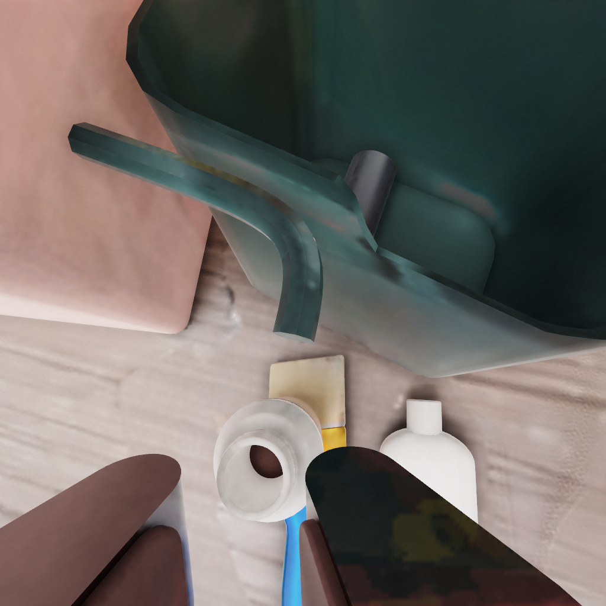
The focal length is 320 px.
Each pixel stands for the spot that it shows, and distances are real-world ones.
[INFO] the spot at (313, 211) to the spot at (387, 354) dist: 116 millimetres
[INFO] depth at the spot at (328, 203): 78 millimetres
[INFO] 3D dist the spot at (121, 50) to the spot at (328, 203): 94 millimetres
